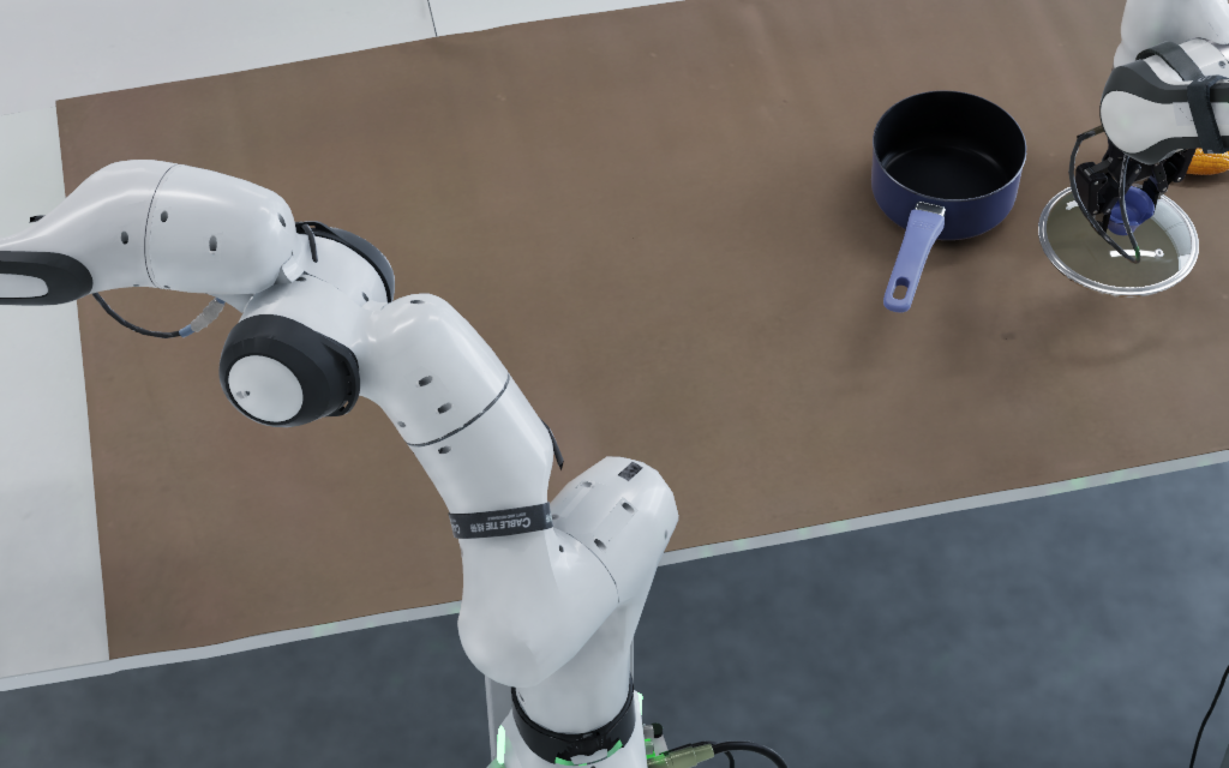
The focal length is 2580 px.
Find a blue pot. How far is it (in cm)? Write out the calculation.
Position in the image: (949, 190)
Endpoints: (876, 201), (1014, 201)
Size in pixels = 1014 - 876 = 138 px
True size: about 15.4 cm
Depth = focal length * true size / size in pixels = 2580 * 15.4 / 138 = 287.9 cm
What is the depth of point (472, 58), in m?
3.086
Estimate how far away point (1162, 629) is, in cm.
347.3
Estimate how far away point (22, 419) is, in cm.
275.6
